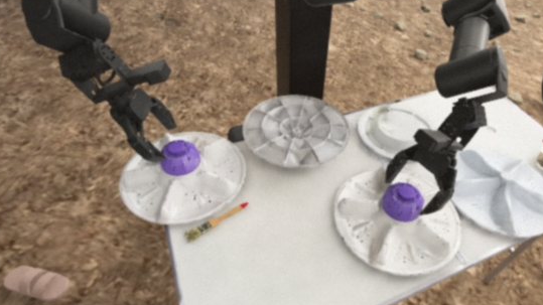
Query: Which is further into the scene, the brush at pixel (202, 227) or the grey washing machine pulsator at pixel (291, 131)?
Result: The grey washing machine pulsator.
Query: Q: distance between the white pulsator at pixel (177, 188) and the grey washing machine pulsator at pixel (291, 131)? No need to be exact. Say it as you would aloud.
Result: Fourteen inches.
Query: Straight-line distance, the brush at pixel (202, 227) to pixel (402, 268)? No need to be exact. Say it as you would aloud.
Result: Eighteen inches.
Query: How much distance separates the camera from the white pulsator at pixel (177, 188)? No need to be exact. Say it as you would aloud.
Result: Thirty-three inches.
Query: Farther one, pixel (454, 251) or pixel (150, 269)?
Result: Pixel (150, 269).
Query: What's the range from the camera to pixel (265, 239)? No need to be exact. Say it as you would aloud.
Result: Thirty-one inches.
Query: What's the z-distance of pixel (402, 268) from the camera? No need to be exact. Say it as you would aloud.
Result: Twenty-eight inches.
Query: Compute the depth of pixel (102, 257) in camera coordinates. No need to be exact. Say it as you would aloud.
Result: Sixty-one inches.
